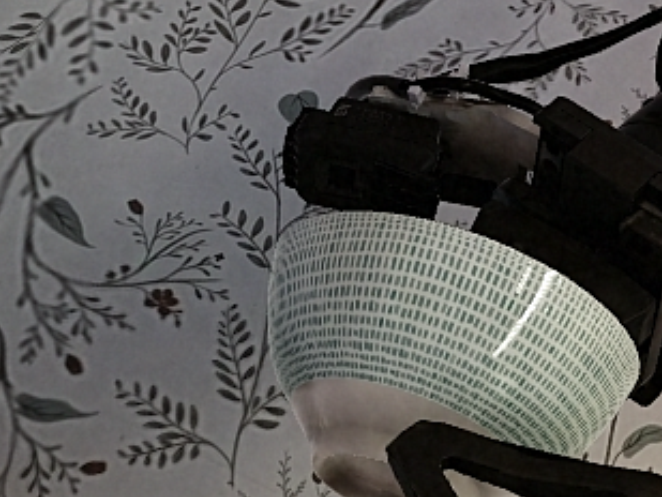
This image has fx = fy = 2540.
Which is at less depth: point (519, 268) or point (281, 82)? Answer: Looks like point (519, 268).
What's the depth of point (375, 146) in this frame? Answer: The camera is 0.838 m from point (375, 146).
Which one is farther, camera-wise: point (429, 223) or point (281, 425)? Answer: The more distant is point (281, 425).
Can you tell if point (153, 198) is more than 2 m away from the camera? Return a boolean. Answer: false
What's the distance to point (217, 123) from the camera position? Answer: I'd estimate 1.126 m.
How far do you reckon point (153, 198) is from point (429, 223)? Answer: Estimated: 0.415 m.
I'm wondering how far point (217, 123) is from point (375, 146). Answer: It comes to 0.296 m.
